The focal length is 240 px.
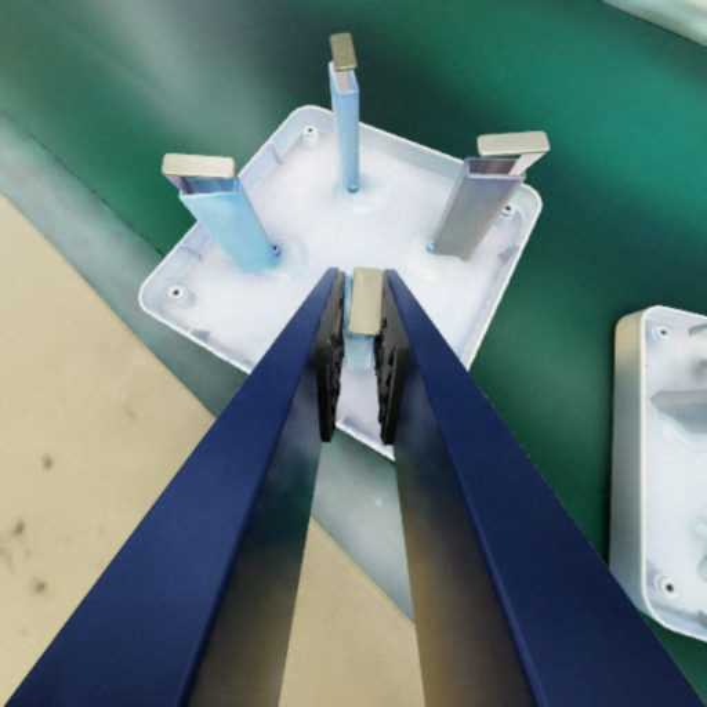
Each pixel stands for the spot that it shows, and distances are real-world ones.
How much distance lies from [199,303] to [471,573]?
13.6 cm

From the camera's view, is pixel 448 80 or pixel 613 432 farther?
pixel 448 80

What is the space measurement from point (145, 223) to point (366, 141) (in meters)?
0.15

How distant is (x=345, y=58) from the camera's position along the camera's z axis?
0.09 m

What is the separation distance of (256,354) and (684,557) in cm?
21.3

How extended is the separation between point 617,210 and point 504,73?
0.467 feet

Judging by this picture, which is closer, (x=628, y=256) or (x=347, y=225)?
(x=347, y=225)

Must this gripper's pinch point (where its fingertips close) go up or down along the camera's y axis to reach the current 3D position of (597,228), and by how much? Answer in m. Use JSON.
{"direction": "up", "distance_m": 0.064}

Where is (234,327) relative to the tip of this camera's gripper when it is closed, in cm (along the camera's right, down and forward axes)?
(-5.9, 0.5, 2.5)

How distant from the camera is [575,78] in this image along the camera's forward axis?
19.0 cm

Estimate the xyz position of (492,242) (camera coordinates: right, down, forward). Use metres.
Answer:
(0.070, -0.056, 0.122)

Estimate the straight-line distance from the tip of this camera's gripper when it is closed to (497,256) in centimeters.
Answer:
8.2

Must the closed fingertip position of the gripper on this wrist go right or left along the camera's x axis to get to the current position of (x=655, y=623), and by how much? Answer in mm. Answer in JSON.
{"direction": "right", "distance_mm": 131}

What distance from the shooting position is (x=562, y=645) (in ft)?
0.04

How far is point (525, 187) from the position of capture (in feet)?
0.39

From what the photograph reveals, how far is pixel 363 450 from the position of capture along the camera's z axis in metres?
0.12

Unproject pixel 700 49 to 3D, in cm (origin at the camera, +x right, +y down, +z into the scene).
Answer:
(28.4, -24.9, 19.7)

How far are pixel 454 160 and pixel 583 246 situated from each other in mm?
103

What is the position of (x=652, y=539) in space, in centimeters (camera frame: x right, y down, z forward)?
(13.6, 8.5, 11.0)

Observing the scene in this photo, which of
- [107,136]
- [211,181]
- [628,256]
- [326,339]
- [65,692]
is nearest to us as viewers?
[65,692]

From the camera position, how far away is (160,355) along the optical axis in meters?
0.13

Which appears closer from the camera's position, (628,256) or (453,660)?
(453,660)

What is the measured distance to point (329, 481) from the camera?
117 mm

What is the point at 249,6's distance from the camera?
0.21 m

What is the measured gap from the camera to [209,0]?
0.709 feet

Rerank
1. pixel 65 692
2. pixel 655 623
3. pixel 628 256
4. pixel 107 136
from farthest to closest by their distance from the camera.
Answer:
pixel 107 136 > pixel 628 256 > pixel 655 623 > pixel 65 692

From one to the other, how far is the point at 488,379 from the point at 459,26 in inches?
11.89
